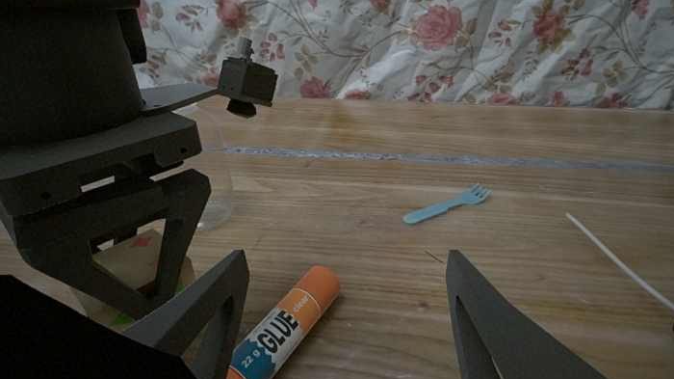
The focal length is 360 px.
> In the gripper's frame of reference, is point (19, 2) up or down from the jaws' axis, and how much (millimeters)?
Up by 81mm.
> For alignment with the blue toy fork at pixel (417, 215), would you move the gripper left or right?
Right.
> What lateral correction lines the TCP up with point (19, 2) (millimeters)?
Left by 103mm.
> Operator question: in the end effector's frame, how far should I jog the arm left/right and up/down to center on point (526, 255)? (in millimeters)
Right by 144mm, down by 135mm.
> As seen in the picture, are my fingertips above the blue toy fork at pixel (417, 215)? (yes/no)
No.
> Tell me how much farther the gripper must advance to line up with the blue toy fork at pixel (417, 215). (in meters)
Approx. 0.186m.
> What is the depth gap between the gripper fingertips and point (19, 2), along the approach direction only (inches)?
Approx. 1.3in.
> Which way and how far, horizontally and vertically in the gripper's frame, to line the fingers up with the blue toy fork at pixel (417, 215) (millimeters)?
Right by 56mm, down by 137mm.
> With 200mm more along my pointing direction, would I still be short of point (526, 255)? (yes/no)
No.
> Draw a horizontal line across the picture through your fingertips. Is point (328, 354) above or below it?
Below.
